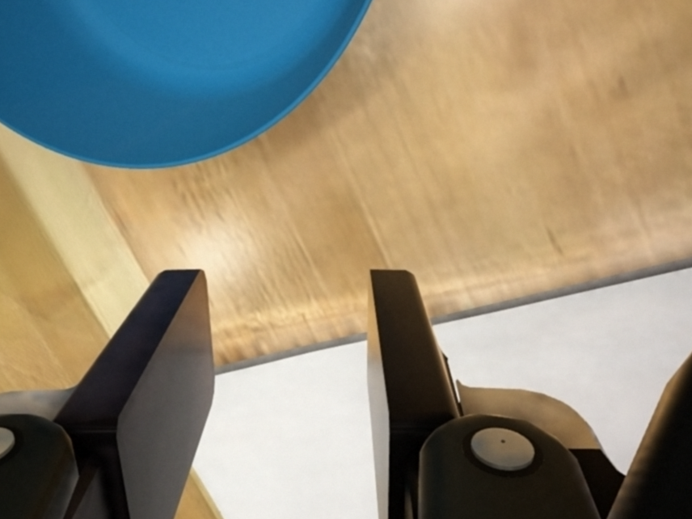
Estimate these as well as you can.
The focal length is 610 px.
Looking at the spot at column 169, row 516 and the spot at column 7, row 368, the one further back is the spot at column 7, row 368.
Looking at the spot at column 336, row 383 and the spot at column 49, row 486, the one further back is the spot at column 336, row 383.
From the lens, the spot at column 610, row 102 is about 15 cm away.
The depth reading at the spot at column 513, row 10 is 15 cm.
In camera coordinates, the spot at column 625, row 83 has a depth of 15 cm.
